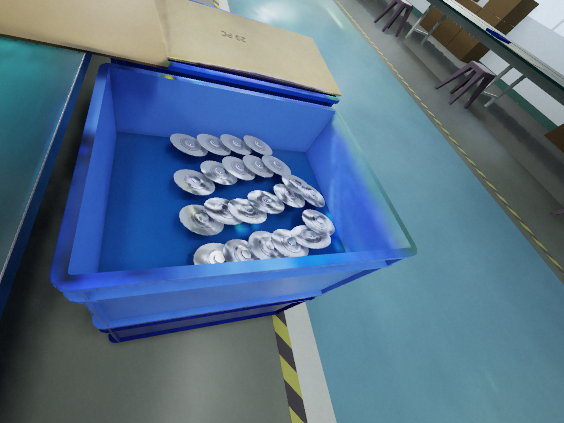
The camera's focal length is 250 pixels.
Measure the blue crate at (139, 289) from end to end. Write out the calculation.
Actual size ≈ 58.6 cm
Endpoints: (70, 188), (410, 256)
Size in pixels = √((410 − 70)² + (256 − 188)²) = 347 px
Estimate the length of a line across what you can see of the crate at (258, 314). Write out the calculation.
Actual size ≈ 58.2 cm
Endpoints: (108, 336), (291, 307)
Size in pixels = √((291 − 108)² + (336 − 307)²) = 185 px
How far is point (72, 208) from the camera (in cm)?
32.2
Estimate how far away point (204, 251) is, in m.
0.481
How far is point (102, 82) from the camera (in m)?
0.468
